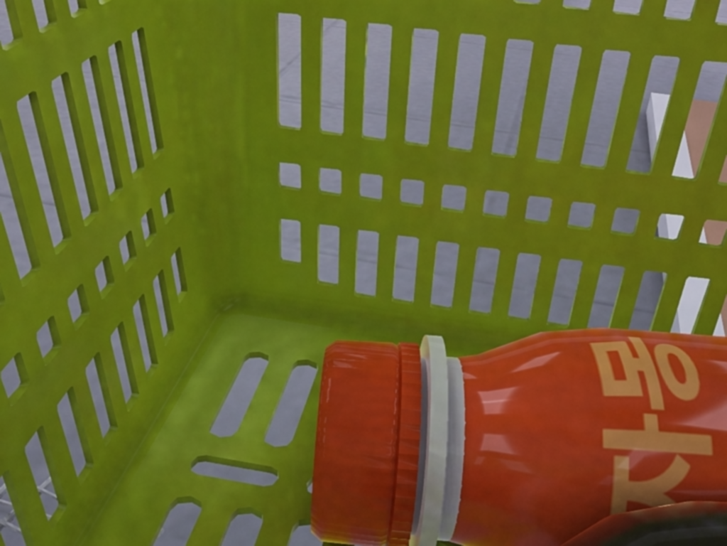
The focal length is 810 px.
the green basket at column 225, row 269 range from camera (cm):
23.2
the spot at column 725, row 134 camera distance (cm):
19.7
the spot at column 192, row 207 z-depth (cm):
21.6
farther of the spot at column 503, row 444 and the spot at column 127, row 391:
spot at column 127, row 391
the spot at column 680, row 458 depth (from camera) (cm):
13.3
